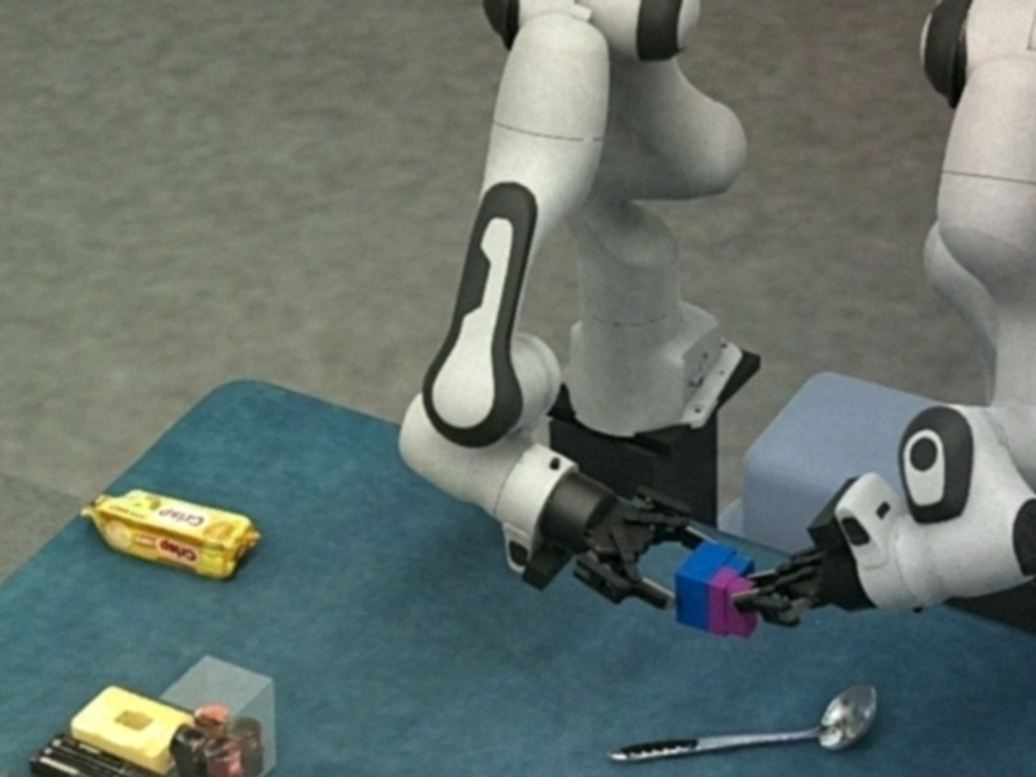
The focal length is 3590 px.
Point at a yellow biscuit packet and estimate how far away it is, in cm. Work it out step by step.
Position in the image: (136, 523)
Opposite edges: (159, 562), (177, 501)
Apparent size = √((177 − 159)² + (562 − 501)²) = 64 px
Real size ≈ 6.9 cm
Distance from the camera = focal length × real size / apparent size = 3590 × 6.9 / 64 = 387.0 cm
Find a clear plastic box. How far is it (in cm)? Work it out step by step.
Position in the image: (251, 755)
Opposite edges: (160, 731), (275, 731)
Apparent size = 275 − 160 = 115 px
Real size ≈ 11.7 cm
Distance from the camera = focal length × real size / apparent size = 3590 × 11.7 / 115 = 365.2 cm
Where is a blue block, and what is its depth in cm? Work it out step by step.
Position in the image: (695, 570)
Opposite edges: (676, 622), (734, 548)
Apparent size = √((734 − 676)² + (622 − 548)²) = 94 px
Real size ≈ 9.4 cm
Distance from the camera = focal length × real size / apparent size = 3590 × 9.4 / 94 = 359.0 cm
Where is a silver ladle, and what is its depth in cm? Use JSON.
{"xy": [835, 726], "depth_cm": 364.5}
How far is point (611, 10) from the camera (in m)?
3.544
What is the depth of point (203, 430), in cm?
413.5
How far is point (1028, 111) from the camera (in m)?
3.275
